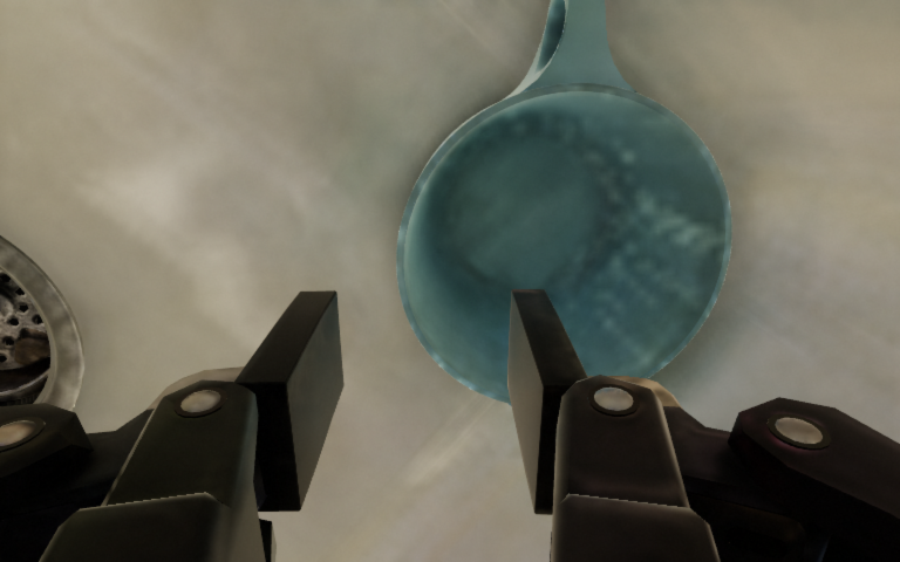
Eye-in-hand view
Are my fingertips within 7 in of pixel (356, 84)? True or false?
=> True.
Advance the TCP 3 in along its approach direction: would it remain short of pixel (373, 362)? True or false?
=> True.
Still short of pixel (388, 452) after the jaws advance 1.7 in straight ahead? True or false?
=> True.
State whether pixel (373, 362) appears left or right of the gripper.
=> Left, no doubt.
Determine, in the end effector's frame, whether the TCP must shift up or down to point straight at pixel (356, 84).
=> Shift up.
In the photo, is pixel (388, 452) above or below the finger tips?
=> Pixel (388, 452) appears below the finger tips in the photo.
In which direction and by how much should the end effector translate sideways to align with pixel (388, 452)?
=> 0.9 in left, more or less.
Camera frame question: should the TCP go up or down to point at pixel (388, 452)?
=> Down, in the image.
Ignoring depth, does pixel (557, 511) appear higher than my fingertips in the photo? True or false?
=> False.
